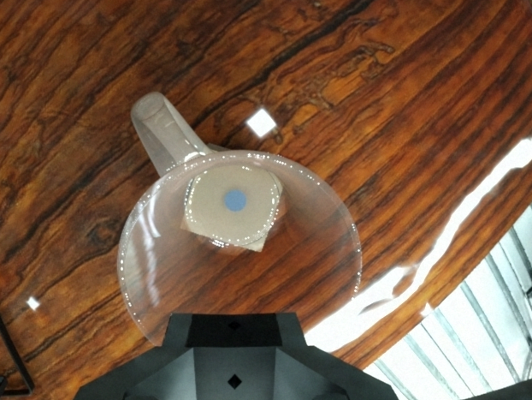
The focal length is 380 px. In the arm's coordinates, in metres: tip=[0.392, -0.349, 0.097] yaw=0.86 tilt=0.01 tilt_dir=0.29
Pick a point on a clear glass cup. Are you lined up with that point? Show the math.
Clear glass cup: at (221, 255)
Going straight down, the gripper lands at: (230, 199)
Gap right in the image ≈ -0.006 m
Gap up in the image ≈ -0.036 m
Image right, in the arm's axes = (cos(yaw), sin(yaw)) = (cos(0.86), sin(0.86)) = (0.652, 0.758)
Image up, in the arm's axes = (-sin(yaw), cos(yaw)) = (-0.758, 0.652)
Move = gap right · image right + gap up · image up = -0.006 · (0.652, 0.758) + (-0.036) · (-0.758, 0.652) = (0.023, -0.028) m
Goal = tip + move = (0.392, -0.349) + (0.023, -0.028) = (0.415, -0.377) m
Length of the move = √(0.023² + (-0.028)²) = 0.036 m
Lined up (within 0.02 m)? 0.036 ≥ 0.02, so no
